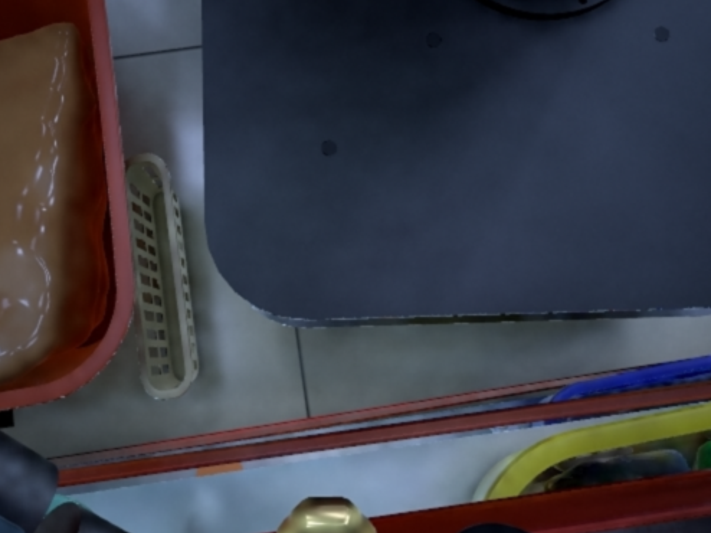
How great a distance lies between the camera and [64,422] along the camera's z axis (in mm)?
929

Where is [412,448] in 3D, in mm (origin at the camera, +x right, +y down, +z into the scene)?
(40, 129, 520)

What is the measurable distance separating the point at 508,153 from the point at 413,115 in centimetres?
8.2

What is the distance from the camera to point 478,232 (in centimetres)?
58.5

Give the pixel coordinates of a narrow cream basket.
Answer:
[180, 311]

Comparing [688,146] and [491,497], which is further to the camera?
[688,146]

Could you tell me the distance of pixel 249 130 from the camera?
58.3cm

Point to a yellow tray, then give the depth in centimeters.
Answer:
(511,483), 39.1 centimeters

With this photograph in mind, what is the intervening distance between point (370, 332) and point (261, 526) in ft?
1.572

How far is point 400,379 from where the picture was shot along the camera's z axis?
964 millimetres

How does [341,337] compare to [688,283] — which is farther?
[341,337]

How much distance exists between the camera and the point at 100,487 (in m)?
0.801

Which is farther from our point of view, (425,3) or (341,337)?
(341,337)

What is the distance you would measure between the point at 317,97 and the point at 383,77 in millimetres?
56

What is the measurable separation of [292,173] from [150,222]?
0.448 meters

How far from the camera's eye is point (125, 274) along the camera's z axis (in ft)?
2.395

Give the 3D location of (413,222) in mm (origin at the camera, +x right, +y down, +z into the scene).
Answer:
(46, -35, 583)

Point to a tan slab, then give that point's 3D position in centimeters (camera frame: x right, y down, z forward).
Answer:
(0, 108), at (-40.2, -17.8, 80.7)

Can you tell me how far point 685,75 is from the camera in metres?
0.612

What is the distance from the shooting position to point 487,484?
1.596ft
